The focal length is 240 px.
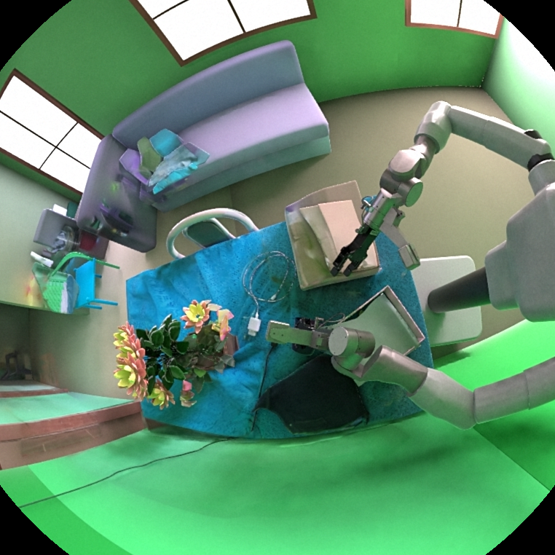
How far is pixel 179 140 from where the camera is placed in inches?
60.58

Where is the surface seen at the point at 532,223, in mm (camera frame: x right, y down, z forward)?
(514, -110, 274)

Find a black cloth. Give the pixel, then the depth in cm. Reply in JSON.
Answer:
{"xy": [323, 399], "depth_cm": 67.4}

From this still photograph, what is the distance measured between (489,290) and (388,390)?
1.457 feet

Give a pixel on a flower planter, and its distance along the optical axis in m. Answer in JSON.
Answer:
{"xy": [216, 338], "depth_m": 0.604}

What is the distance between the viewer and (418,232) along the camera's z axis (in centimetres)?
140.6

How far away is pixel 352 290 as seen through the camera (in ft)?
2.469

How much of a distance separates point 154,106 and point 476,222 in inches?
102.77

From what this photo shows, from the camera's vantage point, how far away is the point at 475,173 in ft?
4.367

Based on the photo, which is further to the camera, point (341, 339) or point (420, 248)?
point (420, 248)

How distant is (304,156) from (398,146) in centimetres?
78.3

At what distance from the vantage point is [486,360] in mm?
800

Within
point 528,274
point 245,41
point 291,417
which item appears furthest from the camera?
point 245,41

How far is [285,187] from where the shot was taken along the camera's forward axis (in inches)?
68.65

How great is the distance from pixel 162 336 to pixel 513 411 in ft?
2.522

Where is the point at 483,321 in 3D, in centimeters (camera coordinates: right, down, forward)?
(138.5, 29.4, 115.9)

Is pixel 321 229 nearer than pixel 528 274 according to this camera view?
No

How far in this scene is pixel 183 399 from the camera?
1.673 feet

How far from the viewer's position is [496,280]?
0.455 metres
